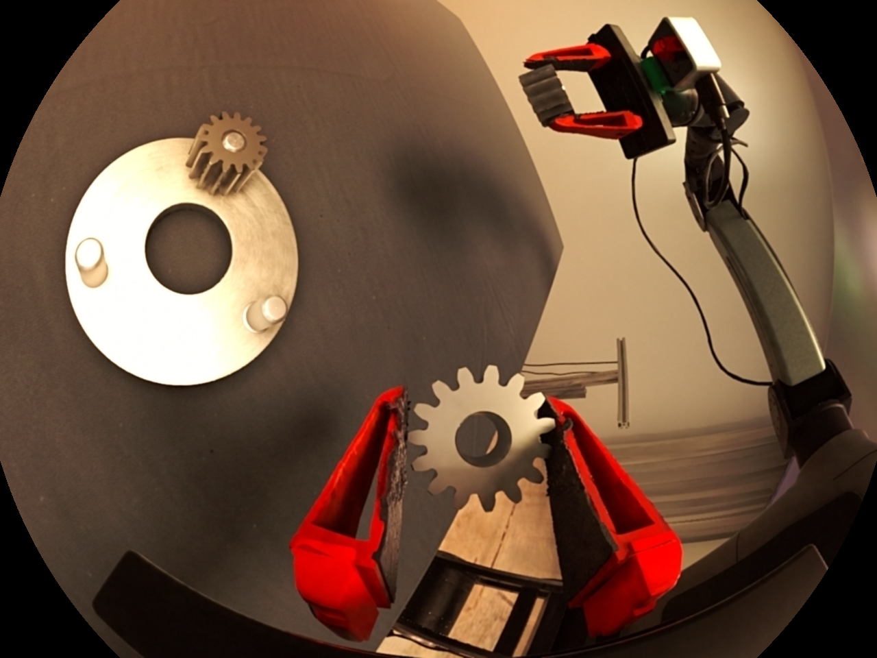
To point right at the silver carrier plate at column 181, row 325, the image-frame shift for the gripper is up.
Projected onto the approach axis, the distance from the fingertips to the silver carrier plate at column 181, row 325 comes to 16 mm.
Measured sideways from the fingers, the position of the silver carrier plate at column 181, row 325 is 136 mm to the left.
